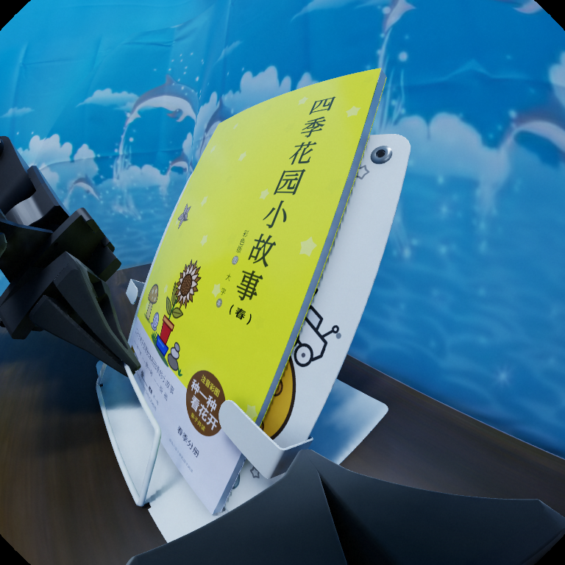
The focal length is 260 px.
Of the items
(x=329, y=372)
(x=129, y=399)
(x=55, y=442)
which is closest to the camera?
(x=329, y=372)

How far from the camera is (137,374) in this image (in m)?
0.170

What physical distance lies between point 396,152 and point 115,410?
232mm

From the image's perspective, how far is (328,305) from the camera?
0.298ft

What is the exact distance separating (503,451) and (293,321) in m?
0.173

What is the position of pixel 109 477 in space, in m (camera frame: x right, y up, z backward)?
(-0.101, -0.114, -0.098)

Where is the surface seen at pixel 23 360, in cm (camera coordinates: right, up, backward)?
(-28.9, -8.7, -17.9)

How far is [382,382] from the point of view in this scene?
0.621 feet

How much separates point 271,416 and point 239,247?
76 millimetres

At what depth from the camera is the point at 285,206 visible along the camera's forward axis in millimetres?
109

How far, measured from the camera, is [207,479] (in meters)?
0.096

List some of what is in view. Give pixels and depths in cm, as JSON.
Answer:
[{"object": "yellow book", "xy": [287, 175], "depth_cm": 11.4}]

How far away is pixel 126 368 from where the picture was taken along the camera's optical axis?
0.459ft

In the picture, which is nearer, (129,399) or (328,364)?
(328,364)

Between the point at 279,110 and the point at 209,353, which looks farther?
the point at 279,110

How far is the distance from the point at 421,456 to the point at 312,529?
0.149 metres

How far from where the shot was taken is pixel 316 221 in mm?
96

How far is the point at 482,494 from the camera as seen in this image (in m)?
0.080
